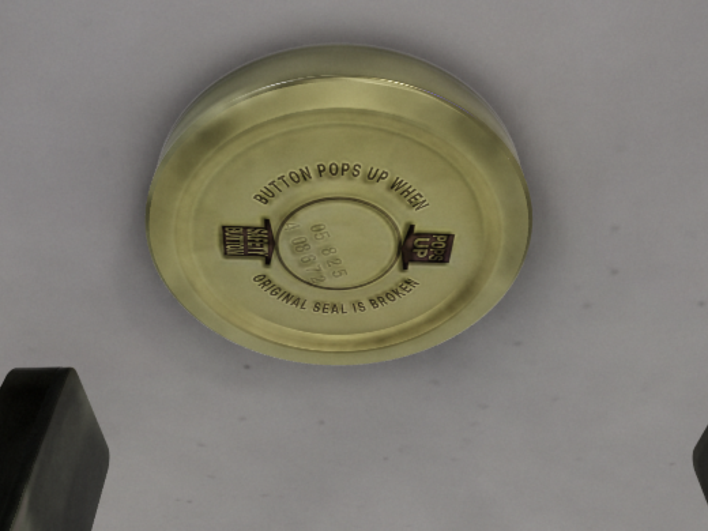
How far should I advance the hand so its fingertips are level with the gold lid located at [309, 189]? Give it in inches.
That'd be 1.0 inches.

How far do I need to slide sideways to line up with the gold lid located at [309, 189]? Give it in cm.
My estimate is 1.3 centimeters left.

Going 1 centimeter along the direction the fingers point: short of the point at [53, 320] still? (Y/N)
Y

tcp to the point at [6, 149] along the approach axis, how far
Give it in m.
0.036 meters forward.

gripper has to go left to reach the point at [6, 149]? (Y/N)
Y

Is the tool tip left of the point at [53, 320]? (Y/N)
N

